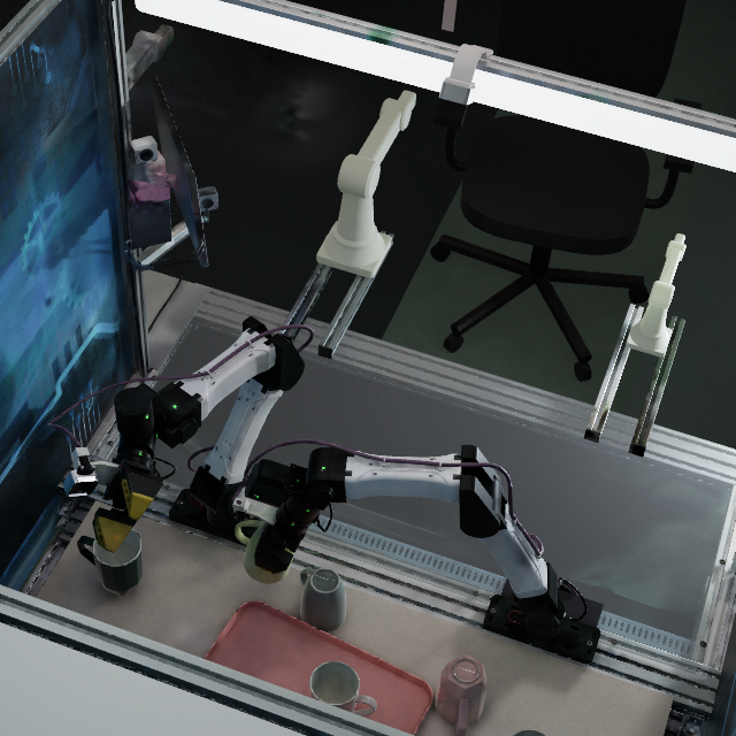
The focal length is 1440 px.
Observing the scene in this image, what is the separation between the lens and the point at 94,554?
8.067ft

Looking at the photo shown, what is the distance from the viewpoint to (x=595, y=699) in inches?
96.60

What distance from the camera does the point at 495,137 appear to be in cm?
390.0

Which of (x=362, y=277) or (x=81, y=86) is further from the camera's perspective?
(x=362, y=277)

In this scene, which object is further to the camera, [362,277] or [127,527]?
[362,277]

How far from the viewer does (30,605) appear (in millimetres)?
1443

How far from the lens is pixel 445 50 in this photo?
2093 millimetres

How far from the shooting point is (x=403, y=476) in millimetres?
2223

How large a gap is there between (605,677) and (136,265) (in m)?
1.067

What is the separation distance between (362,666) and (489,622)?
239 millimetres

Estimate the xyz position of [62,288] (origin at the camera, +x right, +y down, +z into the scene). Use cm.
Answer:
(-52.0, -13.6, 245.0)

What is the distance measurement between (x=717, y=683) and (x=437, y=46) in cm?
119.8

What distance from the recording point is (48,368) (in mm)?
2494

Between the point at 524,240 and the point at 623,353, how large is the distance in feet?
2.647

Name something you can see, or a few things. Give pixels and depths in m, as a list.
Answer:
- grey mug (329, 589): 2.455 m
- pink mug (466, 692): 2.336 m

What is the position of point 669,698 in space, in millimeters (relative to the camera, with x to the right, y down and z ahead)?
(517, 566, 2463)

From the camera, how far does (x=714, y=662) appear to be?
2516 millimetres

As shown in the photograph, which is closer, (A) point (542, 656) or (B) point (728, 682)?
(B) point (728, 682)
